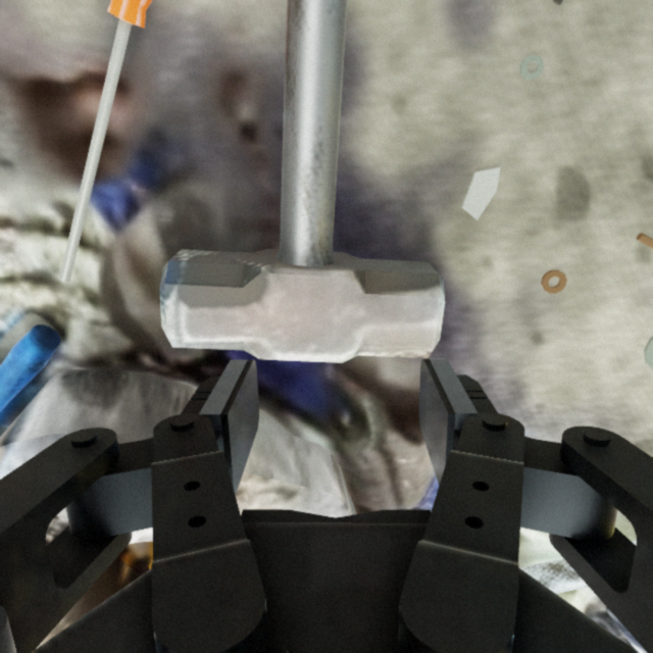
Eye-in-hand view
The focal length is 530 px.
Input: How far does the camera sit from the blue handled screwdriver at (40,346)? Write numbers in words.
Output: twenty-five centimetres
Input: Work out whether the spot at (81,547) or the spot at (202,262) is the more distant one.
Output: the spot at (202,262)
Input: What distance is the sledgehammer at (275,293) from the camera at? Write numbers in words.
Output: twenty-one centimetres
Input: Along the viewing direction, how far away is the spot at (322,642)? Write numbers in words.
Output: six centimetres
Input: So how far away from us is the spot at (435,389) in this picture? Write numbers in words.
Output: thirteen centimetres
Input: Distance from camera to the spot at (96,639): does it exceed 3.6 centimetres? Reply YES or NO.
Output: YES
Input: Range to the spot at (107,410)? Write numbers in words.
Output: twenty-three centimetres
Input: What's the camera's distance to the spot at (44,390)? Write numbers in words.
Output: twenty-six centimetres
